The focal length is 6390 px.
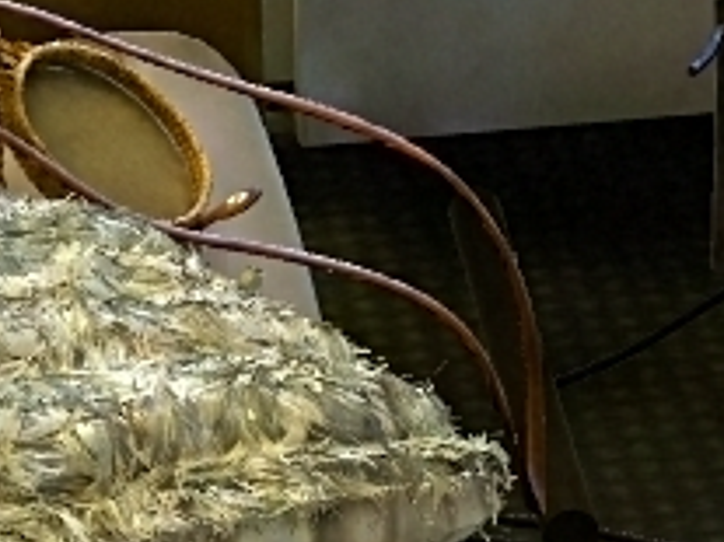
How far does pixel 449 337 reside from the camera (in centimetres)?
442.6

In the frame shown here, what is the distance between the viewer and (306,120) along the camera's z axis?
4.693 metres

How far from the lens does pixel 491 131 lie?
472.1cm

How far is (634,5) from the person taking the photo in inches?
184.84

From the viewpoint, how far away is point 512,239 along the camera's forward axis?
456.1 cm

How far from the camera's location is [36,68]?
3.528 m

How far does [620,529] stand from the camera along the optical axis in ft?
13.710

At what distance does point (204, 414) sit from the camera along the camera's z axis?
3.065m
